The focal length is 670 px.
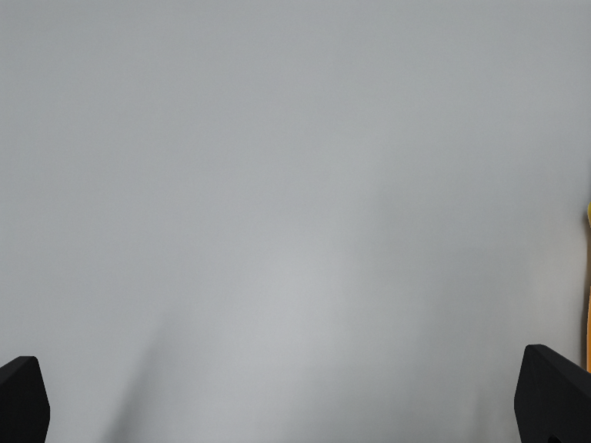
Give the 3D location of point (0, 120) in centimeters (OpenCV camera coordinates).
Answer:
(-8.4, -2.9, 19.0)

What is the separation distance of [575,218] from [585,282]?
0.70 inches

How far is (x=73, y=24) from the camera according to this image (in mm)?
201

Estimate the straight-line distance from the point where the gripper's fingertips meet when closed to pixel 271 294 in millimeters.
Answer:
59

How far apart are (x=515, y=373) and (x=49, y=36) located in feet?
0.530

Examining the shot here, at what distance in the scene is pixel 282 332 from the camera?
6.70 inches

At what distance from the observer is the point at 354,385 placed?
0.166m

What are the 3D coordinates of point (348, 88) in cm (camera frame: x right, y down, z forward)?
(1.5, -3.9, 19.4)

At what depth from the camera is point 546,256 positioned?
177 millimetres

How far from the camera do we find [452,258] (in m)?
0.177

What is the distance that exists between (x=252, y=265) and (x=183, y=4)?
0.085m

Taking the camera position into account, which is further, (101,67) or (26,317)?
(101,67)

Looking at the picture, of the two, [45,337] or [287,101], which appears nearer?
[45,337]

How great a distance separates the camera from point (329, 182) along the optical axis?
184mm

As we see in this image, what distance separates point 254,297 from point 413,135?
0.209 feet

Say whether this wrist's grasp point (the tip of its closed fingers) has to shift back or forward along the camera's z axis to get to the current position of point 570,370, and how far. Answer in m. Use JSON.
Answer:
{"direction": "back", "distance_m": 0.017}

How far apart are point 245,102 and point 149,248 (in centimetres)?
5.0

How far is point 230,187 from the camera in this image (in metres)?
0.184

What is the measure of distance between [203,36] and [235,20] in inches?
0.43

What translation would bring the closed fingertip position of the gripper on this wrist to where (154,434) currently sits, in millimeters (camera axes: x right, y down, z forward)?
(-31, 25, 47)

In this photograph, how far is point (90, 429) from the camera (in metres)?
0.162

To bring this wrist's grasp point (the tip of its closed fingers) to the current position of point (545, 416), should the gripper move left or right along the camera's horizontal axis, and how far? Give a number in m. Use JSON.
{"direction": "right", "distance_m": 0.041}

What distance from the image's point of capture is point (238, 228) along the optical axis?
0.180 m

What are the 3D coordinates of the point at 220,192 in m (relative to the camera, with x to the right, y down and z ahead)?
(-0.020, -0.008, 0.183)
